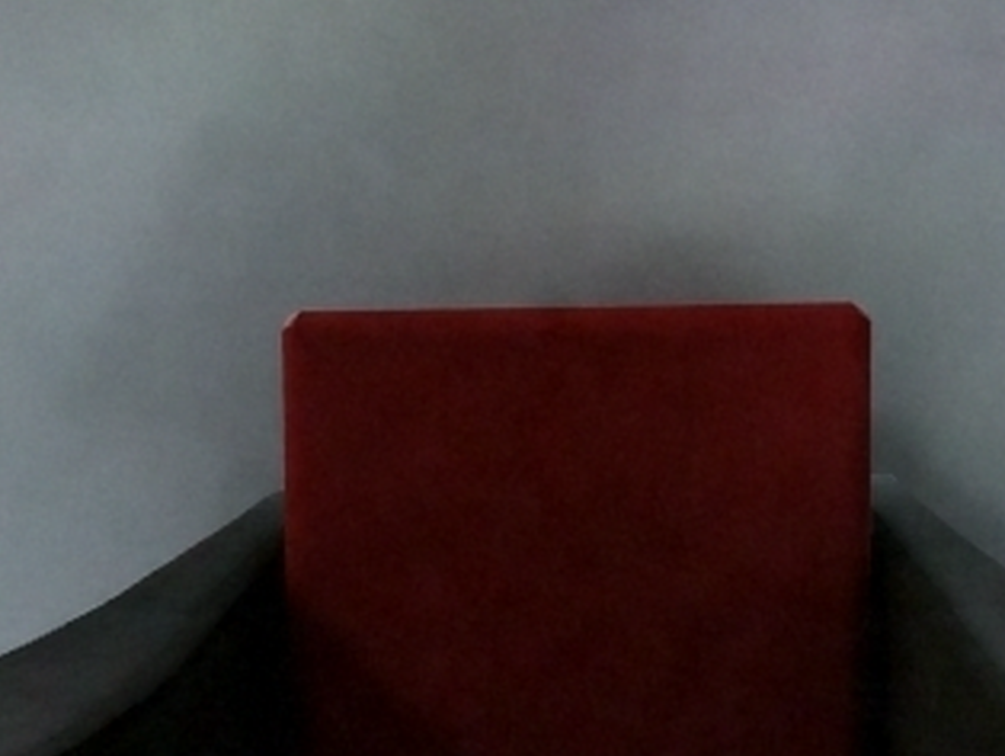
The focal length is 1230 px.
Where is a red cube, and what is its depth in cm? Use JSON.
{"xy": [484, 517], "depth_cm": 10.0}
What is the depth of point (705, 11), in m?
0.146
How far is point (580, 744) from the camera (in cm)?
10.0
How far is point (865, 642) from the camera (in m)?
0.100
